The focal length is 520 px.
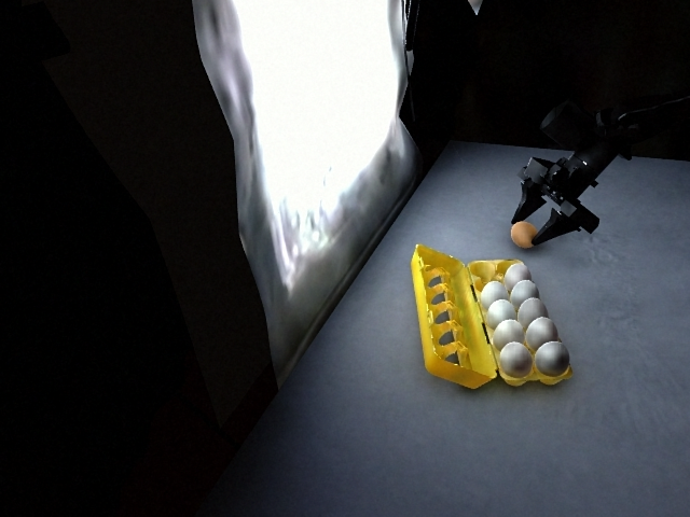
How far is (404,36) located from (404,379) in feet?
2.207

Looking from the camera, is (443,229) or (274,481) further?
(443,229)

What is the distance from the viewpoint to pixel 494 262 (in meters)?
0.879

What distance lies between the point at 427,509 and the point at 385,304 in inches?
13.78

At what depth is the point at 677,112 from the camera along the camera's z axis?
2.639ft

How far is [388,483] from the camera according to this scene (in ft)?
1.939

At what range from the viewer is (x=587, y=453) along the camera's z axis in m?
0.602

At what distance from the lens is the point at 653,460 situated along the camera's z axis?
58.9 centimetres

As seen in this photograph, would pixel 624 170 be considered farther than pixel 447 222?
Yes

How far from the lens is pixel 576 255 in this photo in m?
0.921

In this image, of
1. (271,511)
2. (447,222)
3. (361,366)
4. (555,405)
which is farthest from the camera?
(447,222)

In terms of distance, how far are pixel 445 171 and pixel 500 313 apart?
0.579m

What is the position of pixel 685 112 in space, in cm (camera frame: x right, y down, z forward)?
(52.1, -22.4, 80.1)

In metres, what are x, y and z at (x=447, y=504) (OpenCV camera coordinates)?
(0.111, 0.266, 0.565)

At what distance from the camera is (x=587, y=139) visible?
0.888 m

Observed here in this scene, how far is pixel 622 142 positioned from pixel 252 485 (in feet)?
2.480

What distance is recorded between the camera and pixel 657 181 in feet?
3.673
